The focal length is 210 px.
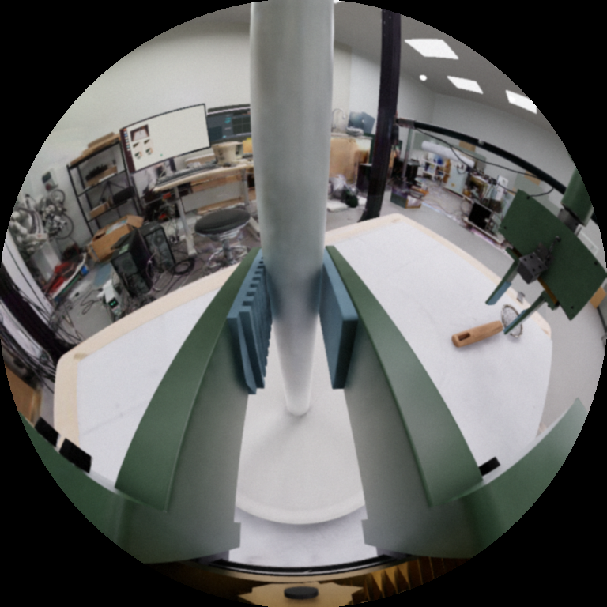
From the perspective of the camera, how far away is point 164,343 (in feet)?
0.789

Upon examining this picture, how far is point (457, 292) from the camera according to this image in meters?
0.314

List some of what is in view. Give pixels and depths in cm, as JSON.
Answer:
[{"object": "wooden handled mesh strainer", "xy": [470, 335], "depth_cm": 23.3}]

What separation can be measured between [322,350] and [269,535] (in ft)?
0.641

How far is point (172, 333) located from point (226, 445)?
0.281m

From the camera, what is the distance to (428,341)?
0.246 meters

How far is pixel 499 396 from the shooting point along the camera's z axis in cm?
17.7

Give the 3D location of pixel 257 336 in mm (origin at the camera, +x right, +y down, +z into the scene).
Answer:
(-10, 7, 47)

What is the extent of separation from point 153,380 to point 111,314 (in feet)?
4.688

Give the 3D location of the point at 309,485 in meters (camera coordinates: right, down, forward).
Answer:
(0.004, 0.138, 0.117)

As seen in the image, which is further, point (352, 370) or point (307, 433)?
point (307, 433)

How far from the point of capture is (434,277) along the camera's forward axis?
1.111ft

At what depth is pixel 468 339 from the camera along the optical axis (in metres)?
0.230

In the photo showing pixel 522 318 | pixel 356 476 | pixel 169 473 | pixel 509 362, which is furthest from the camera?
pixel 509 362

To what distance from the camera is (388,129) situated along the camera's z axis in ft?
2.643

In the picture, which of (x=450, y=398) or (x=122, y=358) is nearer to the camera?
(x=450, y=398)

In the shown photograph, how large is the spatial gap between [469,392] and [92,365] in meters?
0.537

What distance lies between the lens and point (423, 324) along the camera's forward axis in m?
0.266
